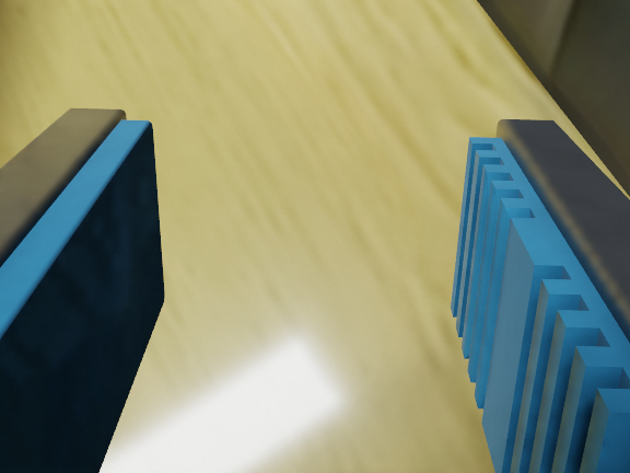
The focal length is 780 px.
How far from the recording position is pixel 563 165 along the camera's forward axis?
2.66 inches

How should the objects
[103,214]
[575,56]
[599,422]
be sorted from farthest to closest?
[575,56], [103,214], [599,422]

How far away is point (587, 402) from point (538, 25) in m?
0.20

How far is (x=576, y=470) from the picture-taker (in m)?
0.05

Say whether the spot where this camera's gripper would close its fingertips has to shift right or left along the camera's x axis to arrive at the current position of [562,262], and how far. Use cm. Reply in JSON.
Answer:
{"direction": "right", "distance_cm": 1.8}

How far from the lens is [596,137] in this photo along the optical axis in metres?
0.23

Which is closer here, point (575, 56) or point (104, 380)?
point (104, 380)

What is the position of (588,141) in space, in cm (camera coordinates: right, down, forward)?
(8.3, -2.9, 23.6)

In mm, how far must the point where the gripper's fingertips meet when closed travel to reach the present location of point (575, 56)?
152

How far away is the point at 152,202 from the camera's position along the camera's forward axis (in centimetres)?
8.1

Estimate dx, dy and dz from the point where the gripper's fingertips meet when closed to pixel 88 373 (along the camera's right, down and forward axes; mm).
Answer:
(-17, 12, -25)

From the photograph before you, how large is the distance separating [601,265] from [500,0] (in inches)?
8.21

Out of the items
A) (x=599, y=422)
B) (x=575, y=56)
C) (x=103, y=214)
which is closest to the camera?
(x=599, y=422)

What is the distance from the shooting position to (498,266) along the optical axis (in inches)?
2.56

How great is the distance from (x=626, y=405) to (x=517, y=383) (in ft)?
0.06

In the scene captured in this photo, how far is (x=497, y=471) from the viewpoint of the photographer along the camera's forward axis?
63 millimetres

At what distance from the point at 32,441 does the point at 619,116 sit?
0.659 feet

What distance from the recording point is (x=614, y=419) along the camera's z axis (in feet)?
0.13

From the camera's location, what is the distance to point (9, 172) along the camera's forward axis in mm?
64

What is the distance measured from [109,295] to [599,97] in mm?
186

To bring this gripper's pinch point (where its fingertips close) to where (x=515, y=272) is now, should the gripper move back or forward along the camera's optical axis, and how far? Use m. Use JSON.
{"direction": "back", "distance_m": 0.026}

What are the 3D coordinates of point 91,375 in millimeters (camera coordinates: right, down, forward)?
(-17, 11, 61)

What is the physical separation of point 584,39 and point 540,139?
0.14 m

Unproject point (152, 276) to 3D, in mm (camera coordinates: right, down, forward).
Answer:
(-17, 4, 82)

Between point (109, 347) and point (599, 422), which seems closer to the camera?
point (599, 422)

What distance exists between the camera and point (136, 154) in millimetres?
73

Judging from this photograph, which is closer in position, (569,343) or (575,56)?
(569,343)
